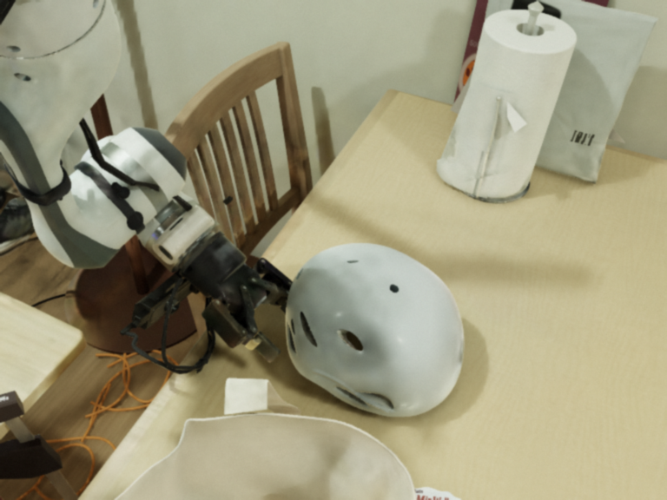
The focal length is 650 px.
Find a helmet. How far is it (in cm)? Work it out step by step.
Pixel: (400, 307)
Edges: (290, 286), (460, 370)
Size in pixels = √((460 - 290)² + (370 - 286)²) = 190 px
Physical size ≈ 23.9 cm
Depth = focal length · physical size / size in pixels = 650 · 23.9 / 190 = 81.8 cm
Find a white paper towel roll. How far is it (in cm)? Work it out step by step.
Pixel: (535, 79)
Edges: (468, 90), (550, 118)
Size in pixels = √((550 - 468)² + (118 - 90)²) = 87 px
Physical size ≈ 13.8 cm
Depth = focal length · physical size / size in pixels = 650 · 13.8 / 87 = 103.1 cm
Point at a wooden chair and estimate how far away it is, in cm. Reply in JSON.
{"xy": [223, 90], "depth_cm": 118.8}
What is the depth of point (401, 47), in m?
1.318
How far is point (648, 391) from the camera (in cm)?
87.5
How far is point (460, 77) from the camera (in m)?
1.285
